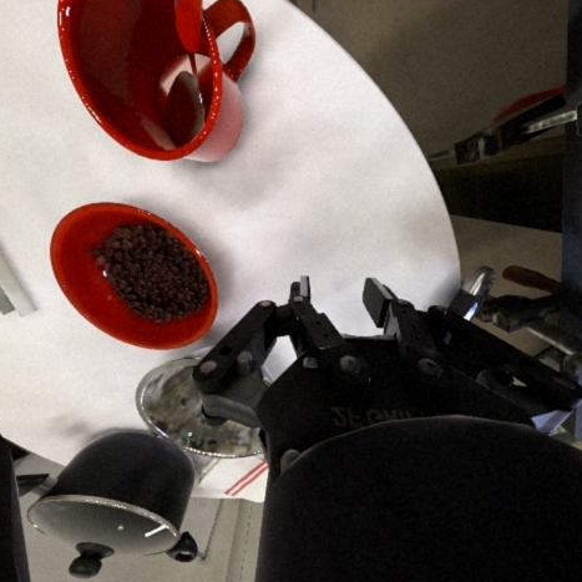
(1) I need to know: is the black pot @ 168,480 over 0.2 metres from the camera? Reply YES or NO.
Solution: YES.
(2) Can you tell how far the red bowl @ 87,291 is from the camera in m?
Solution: 0.235 metres.
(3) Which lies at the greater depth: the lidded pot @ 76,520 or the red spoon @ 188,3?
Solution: The lidded pot.
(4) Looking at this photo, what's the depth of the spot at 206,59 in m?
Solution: 0.174 metres.
